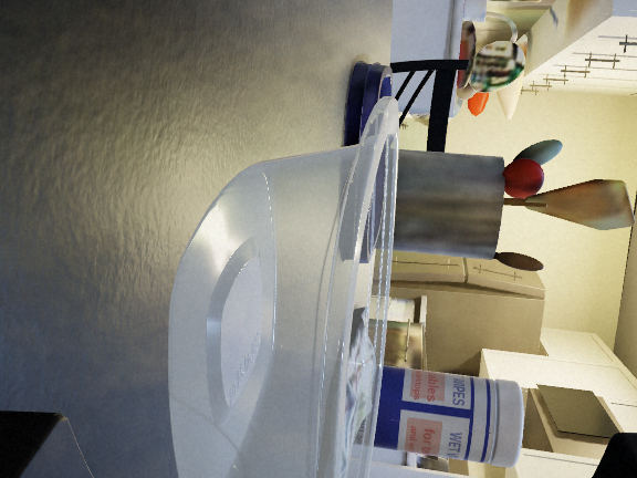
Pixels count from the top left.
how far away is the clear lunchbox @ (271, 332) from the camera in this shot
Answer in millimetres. 157 mm
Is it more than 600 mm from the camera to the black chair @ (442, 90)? yes
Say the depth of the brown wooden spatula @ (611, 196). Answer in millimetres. 662 mm
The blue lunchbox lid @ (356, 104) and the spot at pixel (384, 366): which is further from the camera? the spot at pixel (384, 366)
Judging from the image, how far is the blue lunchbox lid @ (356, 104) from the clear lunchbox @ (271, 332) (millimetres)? 360 mm
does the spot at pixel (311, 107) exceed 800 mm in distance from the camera no
